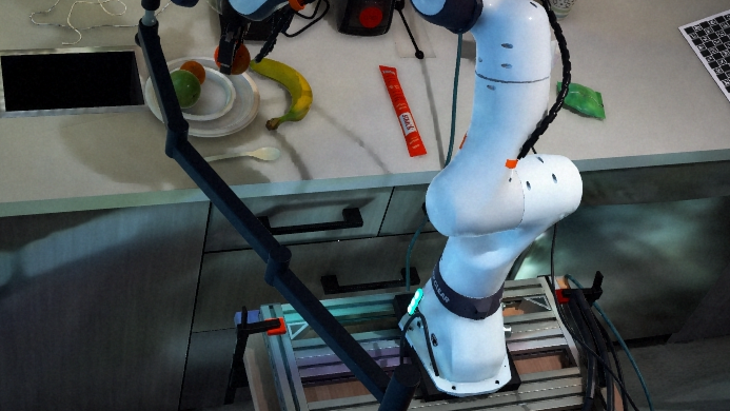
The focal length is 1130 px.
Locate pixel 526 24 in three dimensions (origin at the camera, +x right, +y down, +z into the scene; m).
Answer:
(0.226, -0.253, 1.579)

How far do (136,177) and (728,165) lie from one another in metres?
1.313

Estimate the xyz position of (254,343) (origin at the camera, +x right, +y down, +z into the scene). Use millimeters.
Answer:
(-189, 235, 1929)

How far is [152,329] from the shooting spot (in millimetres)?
2421

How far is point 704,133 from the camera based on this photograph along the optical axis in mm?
2477

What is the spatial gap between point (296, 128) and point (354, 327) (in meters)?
0.455

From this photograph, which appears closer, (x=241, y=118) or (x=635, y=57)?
(x=241, y=118)

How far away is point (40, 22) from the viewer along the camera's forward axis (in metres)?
2.278

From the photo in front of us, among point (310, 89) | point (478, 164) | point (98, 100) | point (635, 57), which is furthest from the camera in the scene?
point (635, 57)

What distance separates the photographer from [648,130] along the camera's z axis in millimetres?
2446

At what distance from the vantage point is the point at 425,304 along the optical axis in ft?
6.203

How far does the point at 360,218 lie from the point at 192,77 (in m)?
0.434

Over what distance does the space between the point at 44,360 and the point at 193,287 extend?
369mm

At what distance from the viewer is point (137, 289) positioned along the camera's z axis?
2295 mm

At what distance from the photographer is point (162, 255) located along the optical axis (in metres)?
2.231

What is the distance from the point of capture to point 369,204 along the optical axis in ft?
7.497

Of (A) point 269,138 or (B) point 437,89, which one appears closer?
(A) point 269,138
